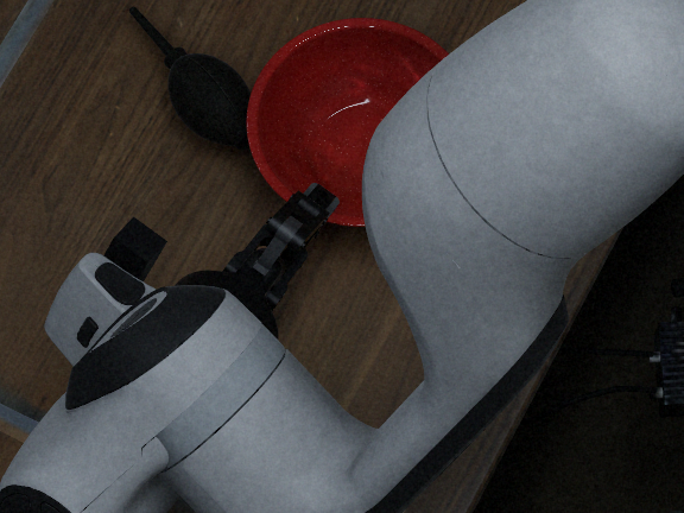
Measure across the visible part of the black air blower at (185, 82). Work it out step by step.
Actual size: about 4.5 cm
Opposite edges: (172, 105), (204, 53)
Apparent size = sqrt((204 - 172)^2 + (105 - 53)^2) = 61 px
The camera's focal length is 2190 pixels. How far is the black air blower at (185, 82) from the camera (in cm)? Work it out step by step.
Depth = focal length * actual size / apparent size = 2190 * 4.5 / 61 = 161.6 cm
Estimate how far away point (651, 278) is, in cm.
248.2
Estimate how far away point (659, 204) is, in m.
2.515
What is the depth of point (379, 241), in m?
1.004
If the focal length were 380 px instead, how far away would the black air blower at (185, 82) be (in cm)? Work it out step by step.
Depth = focal length * actual size / apparent size = 380 * 4.5 / 61 = 28.0 cm
